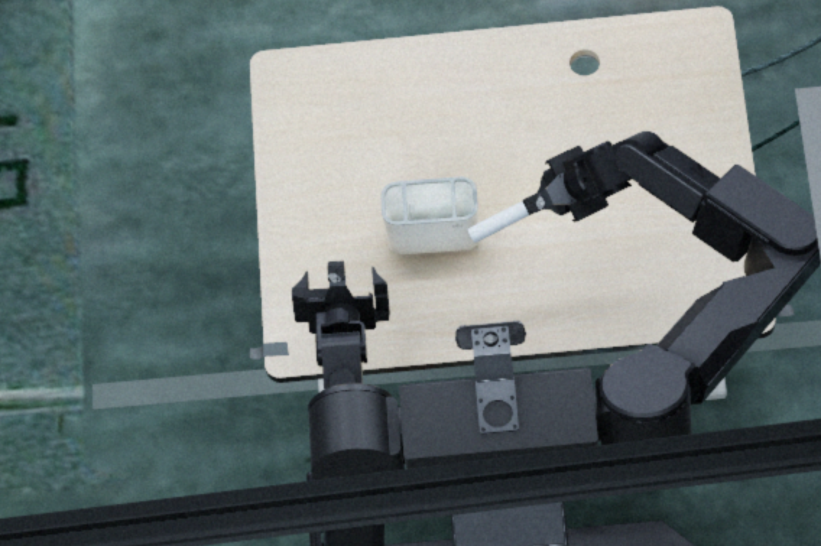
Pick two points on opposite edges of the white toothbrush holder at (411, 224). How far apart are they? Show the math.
Real size ≈ 14.9 cm
Edge pixels: (383, 219), (478, 212)
Apparent size = √((478 - 383)² + (219 - 212)²) = 95 px
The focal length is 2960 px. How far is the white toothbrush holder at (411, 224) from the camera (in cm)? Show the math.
Distance = focal length × real size / apparent size = 2960 × 14.9 / 95 = 464.3 cm
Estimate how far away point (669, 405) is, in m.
3.945
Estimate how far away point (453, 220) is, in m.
4.605
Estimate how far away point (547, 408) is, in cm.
396.9
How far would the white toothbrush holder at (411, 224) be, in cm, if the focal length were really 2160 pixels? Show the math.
Distance = focal length × real size / apparent size = 2160 × 14.9 / 95 = 338.8 cm
